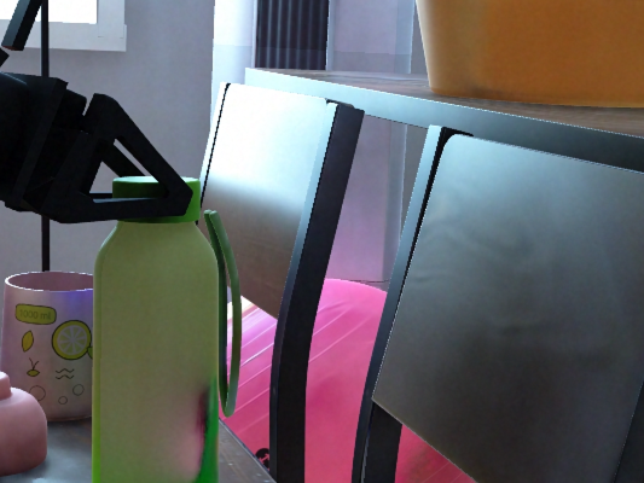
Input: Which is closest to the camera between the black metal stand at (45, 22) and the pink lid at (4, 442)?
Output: the pink lid
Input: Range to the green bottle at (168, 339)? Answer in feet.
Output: 2.3 ft
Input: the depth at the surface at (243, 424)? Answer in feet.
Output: 5.5 ft
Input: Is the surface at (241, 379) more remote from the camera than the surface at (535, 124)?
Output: yes
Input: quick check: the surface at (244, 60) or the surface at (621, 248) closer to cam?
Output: the surface at (621, 248)
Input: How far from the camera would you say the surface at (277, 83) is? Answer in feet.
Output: 4.6 ft
